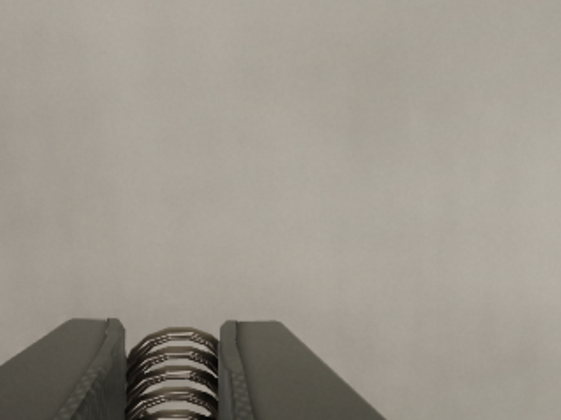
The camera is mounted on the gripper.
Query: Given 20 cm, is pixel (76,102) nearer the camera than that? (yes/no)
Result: Yes.
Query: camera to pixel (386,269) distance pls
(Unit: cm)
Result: 13.0 cm.
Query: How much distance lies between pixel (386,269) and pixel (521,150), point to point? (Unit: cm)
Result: 2.0 cm.
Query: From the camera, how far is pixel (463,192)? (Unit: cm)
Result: 12.6 cm.
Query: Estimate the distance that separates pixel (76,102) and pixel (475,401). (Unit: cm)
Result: 5.8 cm.
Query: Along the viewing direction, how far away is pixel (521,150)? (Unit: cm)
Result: 12.4 cm.
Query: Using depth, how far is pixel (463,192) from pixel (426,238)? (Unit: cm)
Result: 0.7 cm.
